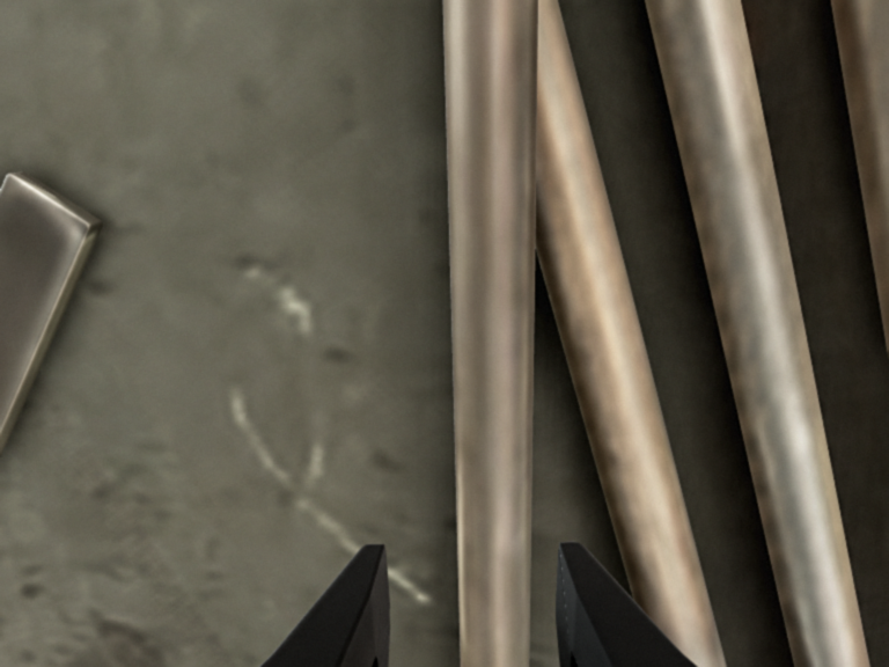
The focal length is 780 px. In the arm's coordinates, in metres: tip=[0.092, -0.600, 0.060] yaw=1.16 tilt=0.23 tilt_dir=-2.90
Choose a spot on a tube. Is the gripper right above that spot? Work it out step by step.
Tube: pixel (807, 557)
Where the gripper would land: (486, 513)
Offset right in the image ≈ 0.053 m
Offset up in the image ≈ -0.009 m
Image right, in the arm's axes = (cos(yaw), sin(yaw)) = (cos(1.16), sin(1.16)) = (0.399, 0.917)
Image up, in the arm's axes = (-sin(yaw), cos(yaw)) = (-0.917, 0.399)
Move = offset right × image right + offset up × image up = 0.053 × (0.399, 0.917) + (-0.009) × (-0.917, 0.399) = (0.029, 0.045) m
Target = tip + move = (0.092, -0.600) + (0.029, 0.045) = (0.121, -0.555) m
Distance to move = √(0.029² + 0.045²) = 0.054 m
Lined up (within 0.02 m)? 0.054 ≥ 0.02, so no
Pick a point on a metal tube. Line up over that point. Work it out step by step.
Metal tube: pixel (504, 251)
Where the gripper would land: (486, 513)
Offset right in the image ≈ 0.003 m
Offset up in the image ≈ 0.044 m
Image right, in the arm's axes = (cos(yaw), sin(yaw)) = (cos(1.16), sin(1.16)) = (0.399, 0.917)
Image up, in the arm's axes = (-sin(yaw), cos(yaw)) = (-0.917, 0.399)
Move = offset right × image right + offset up × image up = 0.003 × (0.399, 0.917) + 0.044 × (-0.917, 0.399) = (-0.039, 0.020) m
Target = tip + move = (0.092, -0.600) + (-0.039, 0.020) = (0.053, -0.580) m
Distance to move = √((-0.039)² + 0.020²) = 0.044 m
Lined up before moving (within 0.02 m)? 0.044 ≥ 0.02, so no
